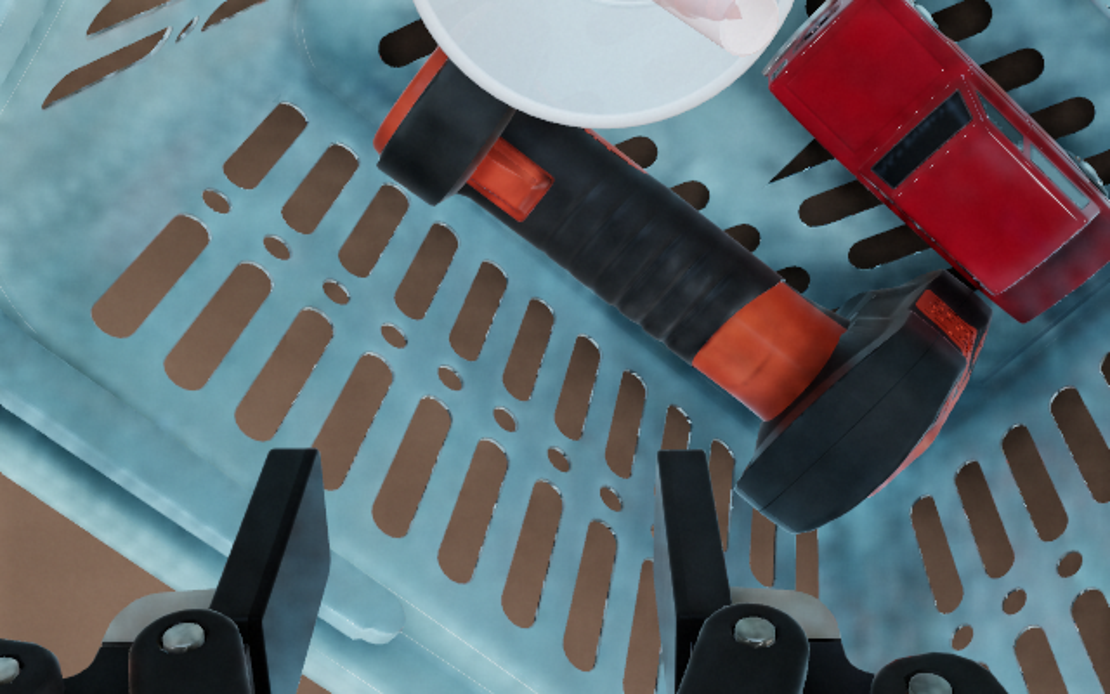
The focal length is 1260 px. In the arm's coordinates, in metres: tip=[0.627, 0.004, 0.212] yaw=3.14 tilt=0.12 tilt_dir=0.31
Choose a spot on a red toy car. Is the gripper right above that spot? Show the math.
Red toy car: at (1055, 203)
Going straight down, the gripper lands at: (609, 53)
Gap right in the picture: about 0.124 m
Gap up in the picture: about -0.026 m
Picture right, in the arm's axes = (cos(yaw), sin(yaw)) = (cos(3.14), sin(3.14)) = (-1.000, 0.002)
Picture up, in the arm's axes = (-sin(yaw), cos(yaw)) = (-0.002, -1.000)
Move = gap right * picture right + gap up * picture up = 0.124 * (-1.000, 0.002) + (-0.026) * (-0.002, -1.000) = (-0.124, 0.026) m
New position = tip + move = (0.627, 0.004) + (-0.124, 0.026) = (0.503, 0.030) m
Distance to move = sqrt((-0.124)^2 + 0.026^2) = 0.127 m
Lined up (within 0.02 m)? 0.127 >= 0.02, so no
